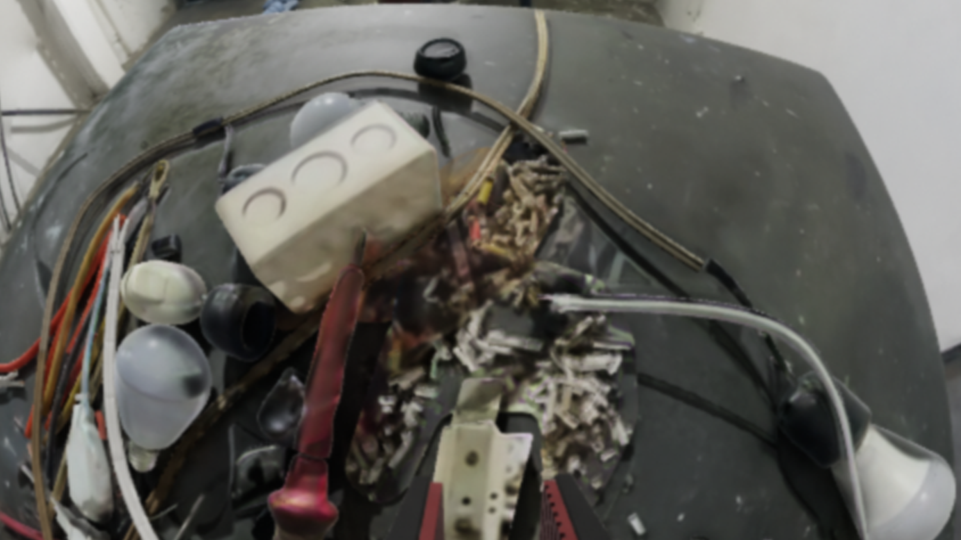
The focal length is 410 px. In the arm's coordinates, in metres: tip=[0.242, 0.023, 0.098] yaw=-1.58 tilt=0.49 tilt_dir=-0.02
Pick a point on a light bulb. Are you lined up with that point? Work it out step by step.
Light bulb: at (177, 385)
Spot straight below the gripper: (485, 498)
Gap right in the image ≈ -0.137 m
Gap up in the image ≈ 0.033 m
Image right, in the arm's axes = (cos(yaw), sin(yaw)) = (cos(-1.58), sin(-1.58)) = (-0.009, -1.000)
Image up, in the arm's axes = (-sin(yaw), cos(yaw)) = (1.000, -0.009)
Move = gap right × image right + gap up × image up = -0.137 × (-0.009, -1.000) + 0.033 × (1.000, -0.009) = (0.034, 0.137) m
New position = tip + move = (0.242, 0.023) + (0.034, 0.137) = (0.276, 0.160) m
Length of the move = √(0.034² + 0.137²) = 0.141 m
Lined up (within 0.02 m)? 0.141 ≥ 0.02, so no
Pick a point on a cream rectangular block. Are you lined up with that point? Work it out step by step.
Cream rectangular block: at (485, 467)
Spot straight below the gripper: (485, 498)
Gap right in the image ≈ 0.000 m
Gap up in the image ≈ 0.013 m
Image right, in the arm's axes = (cos(yaw), sin(yaw)) = (cos(-1.58), sin(-1.58)) = (-0.009, -1.000)
Image up, in the arm's axes = (-sin(yaw), cos(yaw)) = (1.000, -0.009)
Move = gap right × image right + gap up × image up = 0.000 × (-0.009, -1.000) + 0.013 × (1.000, -0.009) = (0.013, 0.000) m
New position = tip + move = (0.242, 0.023) + (0.013, 0.000) = (0.255, 0.023) m
Length of the move = √(0.013² + 0.000²) = 0.013 m
Lined up (within 0.02 m)? 0.013 < 0.02, so yes
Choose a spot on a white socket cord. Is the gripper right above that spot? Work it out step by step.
White socket cord: at (93, 478)
Spot straight below the gripper: (485, 498)
Gap right in the image ≈ -0.214 m
Gap up in the image ≈ -0.032 m, after correcting for the viewing angle (in raw pixels, the point is above the landing spot)
Image right, in the arm's axes = (cos(yaw), sin(yaw)) = (cos(-1.58), sin(-1.58)) = (-0.009, -1.000)
Image up, in the arm's axes = (-sin(yaw), cos(yaw)) = (1.000, -0.009)
Move = gap right × image right + gap up × image up = -0.214 × (-0.009, -1.000) + (-0.032) × (1.000, -0.009) = (-0.030, 0.214) m
New position = tip + move = (0.242, 0.023) + (-0.030, 0.214) = (0.212, 0.237) m
Length of the move = √((-0.030)² + 0.214²) = 0.216 m
Lined up (within 0.02 m)? 0.216 ≥ 0.02, so no
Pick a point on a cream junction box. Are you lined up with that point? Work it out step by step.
Cream junction box: at (311, 239)
Spot straight below the gripper: (485, 498)
Gap right in the image ≈ -0.074 m
Gap up in the image ≈ 0.101 m
Image right, in the arm's axes = (cos(yaw), sin(yaw)) = (cos(-1.58), sin(-1.58)) = (-0.009, -1.000)
Image up, in the arm's axes = (-sin(yaw), cos(yaw)) = (1.000, -0.009)
Move = gap right × image right + gap up × image up = -0.074 × (-0.009, -1.000) + 0.101 × (1.000, -0.009) = (0.102, 0.073) m
New position = tip + move = (0.242, 0.023) + (0.102, 0.073) = (0.344, 0.096) m
Length of the move = √(0.102² + 0.073²) = 0.125 m
Lined up (within 0.02 m)? 0.125 ≥ 0.02, so no
